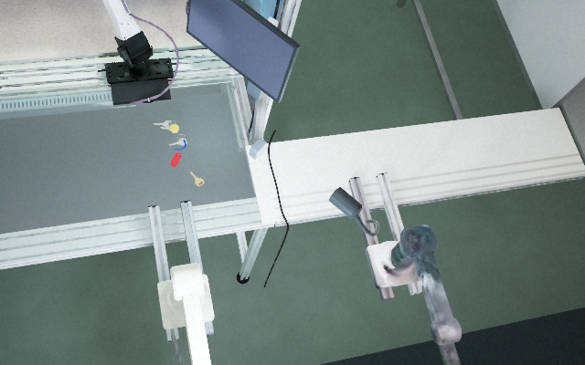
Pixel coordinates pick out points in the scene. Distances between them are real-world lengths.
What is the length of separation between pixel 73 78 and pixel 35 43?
170mm

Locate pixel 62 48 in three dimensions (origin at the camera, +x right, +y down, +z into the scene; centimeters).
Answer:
(-71.0, -41.4, 190.0)

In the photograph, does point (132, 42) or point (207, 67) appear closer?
point (132, 42)

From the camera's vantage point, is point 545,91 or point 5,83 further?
point 545,91

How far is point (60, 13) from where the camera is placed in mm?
1950

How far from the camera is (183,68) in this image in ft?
6.38

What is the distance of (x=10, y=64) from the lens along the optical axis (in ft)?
6.13

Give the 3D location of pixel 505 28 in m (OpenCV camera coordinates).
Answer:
(0.812, -0.586, 2.339)

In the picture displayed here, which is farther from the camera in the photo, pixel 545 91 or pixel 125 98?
pixel 545 91

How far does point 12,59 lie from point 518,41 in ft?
5.68

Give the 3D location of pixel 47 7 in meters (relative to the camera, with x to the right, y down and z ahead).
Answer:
(-0.775, -0.555, 1.950)

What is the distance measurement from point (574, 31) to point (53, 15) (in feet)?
5.45

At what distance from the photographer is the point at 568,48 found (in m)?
2.02

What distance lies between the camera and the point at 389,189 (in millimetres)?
1860

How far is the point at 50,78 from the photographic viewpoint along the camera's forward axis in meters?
1.85

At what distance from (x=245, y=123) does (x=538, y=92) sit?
1.07 meters

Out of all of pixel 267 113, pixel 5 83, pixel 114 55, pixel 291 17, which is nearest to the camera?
pixel 291 17

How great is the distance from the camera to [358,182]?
1853 millimetres

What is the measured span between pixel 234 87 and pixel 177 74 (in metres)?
0.18

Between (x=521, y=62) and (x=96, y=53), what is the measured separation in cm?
150.2

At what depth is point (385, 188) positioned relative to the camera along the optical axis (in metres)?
1.86

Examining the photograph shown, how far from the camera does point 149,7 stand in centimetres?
201.7

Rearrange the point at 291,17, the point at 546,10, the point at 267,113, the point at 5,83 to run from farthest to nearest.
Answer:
the point at 546,10
the point at 5,83
the point at 267,113
the point at 291,17
